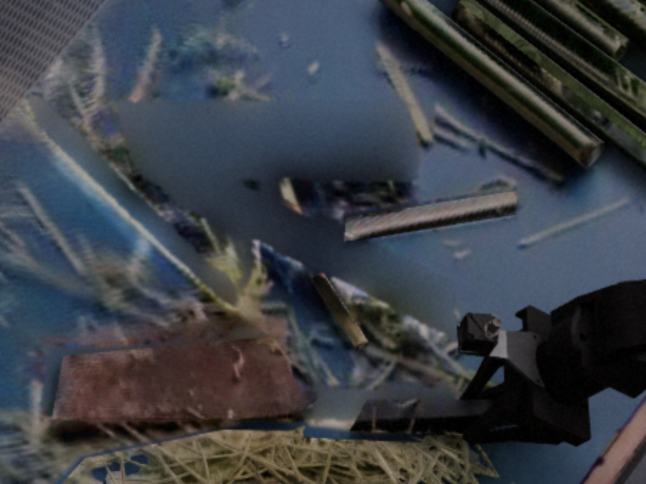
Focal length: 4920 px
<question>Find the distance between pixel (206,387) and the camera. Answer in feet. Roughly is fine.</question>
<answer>13 feet.</answer>
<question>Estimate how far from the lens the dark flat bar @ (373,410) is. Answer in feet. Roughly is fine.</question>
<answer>13 feet.</answer>
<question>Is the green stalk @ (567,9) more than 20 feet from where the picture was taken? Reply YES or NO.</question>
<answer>NO.</answer>
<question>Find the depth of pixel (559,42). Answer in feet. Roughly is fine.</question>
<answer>13 feet.</answer>
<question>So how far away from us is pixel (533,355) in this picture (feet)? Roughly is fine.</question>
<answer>13 feet.</answer>
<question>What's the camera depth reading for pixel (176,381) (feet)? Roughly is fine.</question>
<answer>13 feet.</answer>
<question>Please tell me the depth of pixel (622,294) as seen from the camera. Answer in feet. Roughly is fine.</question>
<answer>13 feet.</answer>
